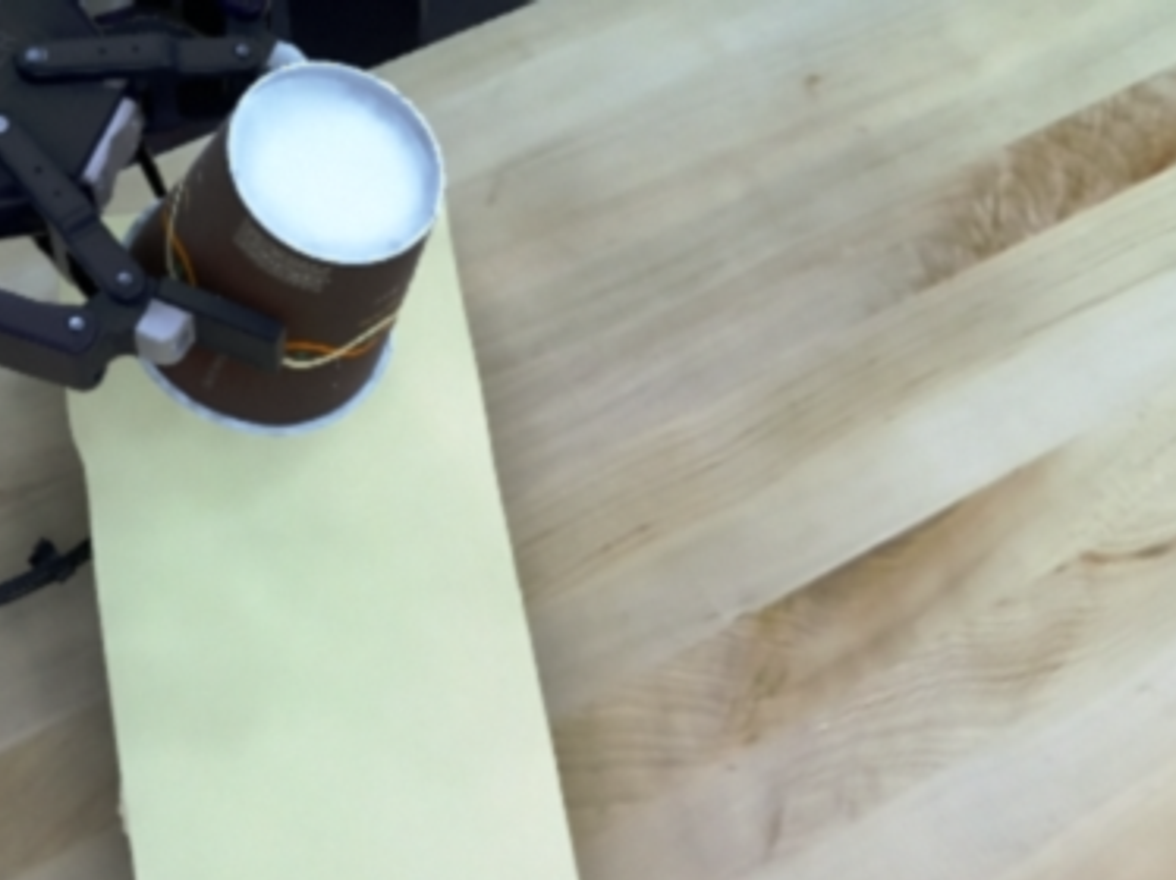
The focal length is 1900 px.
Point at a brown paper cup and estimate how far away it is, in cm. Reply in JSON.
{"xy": [294, 161], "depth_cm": 52.4}
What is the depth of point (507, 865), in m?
0.61
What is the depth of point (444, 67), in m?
0.78
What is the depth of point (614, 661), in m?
0.69
